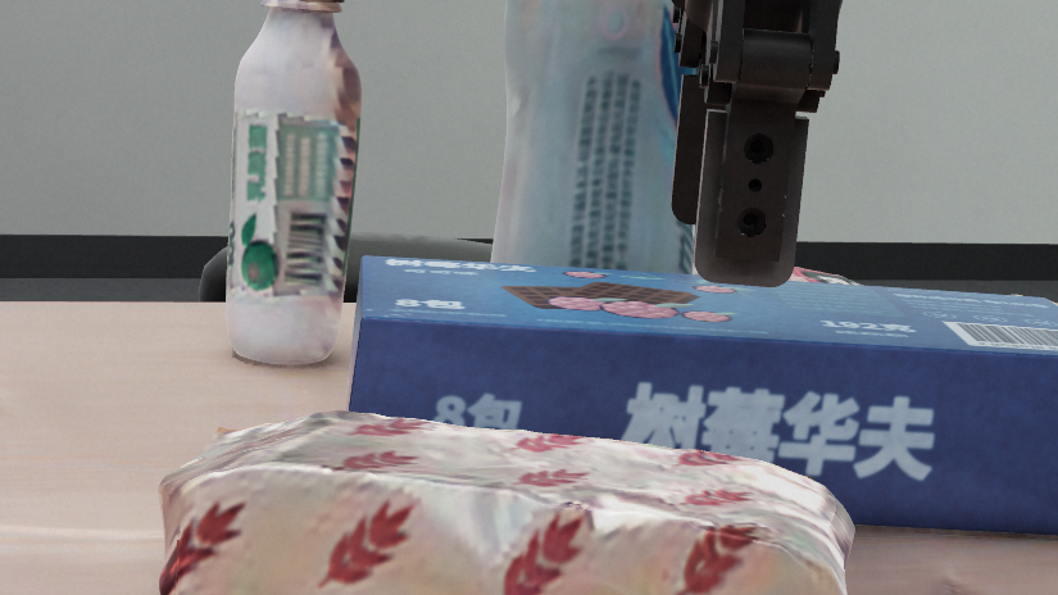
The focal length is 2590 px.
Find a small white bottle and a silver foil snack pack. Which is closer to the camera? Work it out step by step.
Small white bottle: pixel (277, 243), depth ≈ 83.4 cm
Silver foil snack pack: pixel (620, 514), depth ≈ 56.3 cm
Compare the depths: 56.3 < 83.4
Closer to the camera: silver foil snack pack
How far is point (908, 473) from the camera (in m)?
0.697
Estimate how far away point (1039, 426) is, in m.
0.698
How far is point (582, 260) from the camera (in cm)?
80.4
